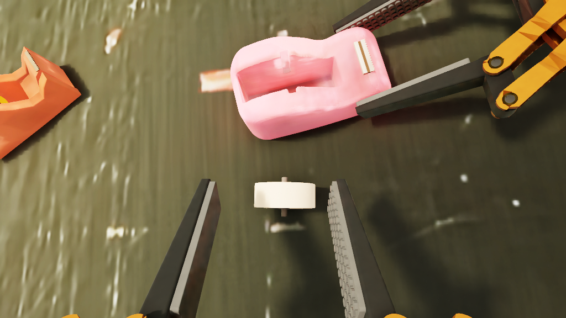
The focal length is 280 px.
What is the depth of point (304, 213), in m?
0.203
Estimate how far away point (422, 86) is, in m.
0.158
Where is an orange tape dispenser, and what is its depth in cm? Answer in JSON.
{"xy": [17, 125], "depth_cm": 22.3}
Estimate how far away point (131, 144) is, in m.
0.227
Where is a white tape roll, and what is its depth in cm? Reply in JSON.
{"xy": [289, 197], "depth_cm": 16.7}
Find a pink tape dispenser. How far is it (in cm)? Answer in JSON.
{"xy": [286, 71], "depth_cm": 19.3}
